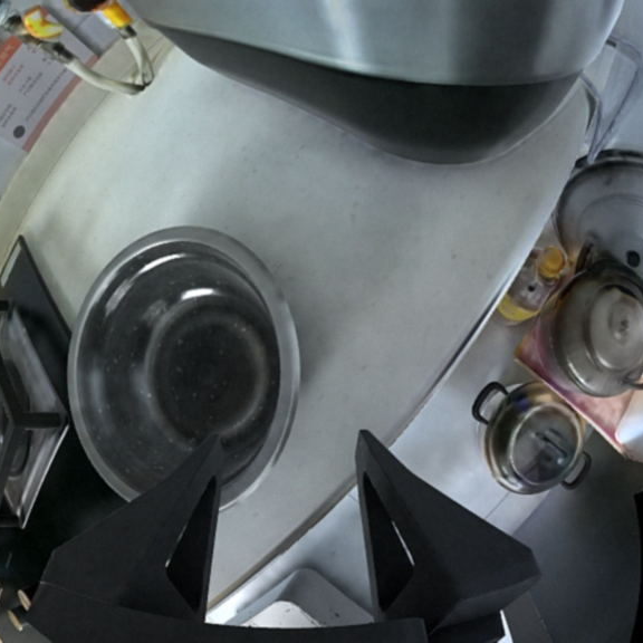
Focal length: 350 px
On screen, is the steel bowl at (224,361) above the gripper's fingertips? yes
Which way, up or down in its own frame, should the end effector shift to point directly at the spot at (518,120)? up
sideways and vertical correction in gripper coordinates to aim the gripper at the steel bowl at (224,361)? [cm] left by 4.5 centimeters; down by 3.7 centimeters
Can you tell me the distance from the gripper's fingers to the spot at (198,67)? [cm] 40.9 centimeters
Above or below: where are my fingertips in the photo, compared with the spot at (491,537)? above
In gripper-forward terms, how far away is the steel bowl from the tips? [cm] 11.5 centimeters
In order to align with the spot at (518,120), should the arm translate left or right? right
